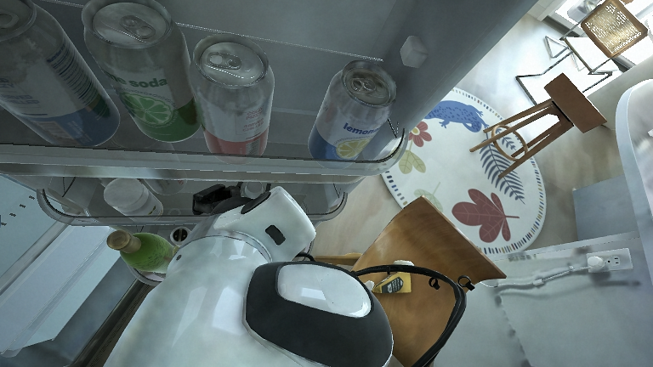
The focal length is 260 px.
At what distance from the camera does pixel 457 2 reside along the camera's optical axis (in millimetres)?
188

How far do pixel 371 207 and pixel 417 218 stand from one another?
69.2 cm

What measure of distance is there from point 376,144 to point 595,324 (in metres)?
1.025

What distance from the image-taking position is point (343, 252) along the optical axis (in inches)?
55.22

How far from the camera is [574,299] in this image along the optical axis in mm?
871

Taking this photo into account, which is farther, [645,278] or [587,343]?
[587,343]

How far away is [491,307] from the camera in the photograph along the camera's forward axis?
3.763 feet

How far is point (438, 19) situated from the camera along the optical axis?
206 mm

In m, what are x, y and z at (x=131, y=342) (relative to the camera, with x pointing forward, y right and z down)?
(0.131, -0.100, 0.082)

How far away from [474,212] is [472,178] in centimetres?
27.3

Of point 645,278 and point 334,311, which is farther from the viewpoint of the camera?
point 645,278

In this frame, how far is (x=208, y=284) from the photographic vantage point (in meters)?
0.165

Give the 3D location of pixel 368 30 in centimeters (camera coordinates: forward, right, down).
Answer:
(25.4, 4.2, -15.2)

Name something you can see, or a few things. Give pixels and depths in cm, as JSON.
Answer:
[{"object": "stool", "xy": [564, 93], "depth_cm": 143.4}, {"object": "lemon soda can", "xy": [354, 94], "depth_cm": 22.4}, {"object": "crisper drawer", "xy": [51, 267], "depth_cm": 67.5}, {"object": "bright green bottle", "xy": [137, 254], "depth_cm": 42.6}]

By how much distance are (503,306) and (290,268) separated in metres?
1.288

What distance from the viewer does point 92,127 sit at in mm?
234

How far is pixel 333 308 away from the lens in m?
0.163

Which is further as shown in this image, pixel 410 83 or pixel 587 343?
pixel 587 343
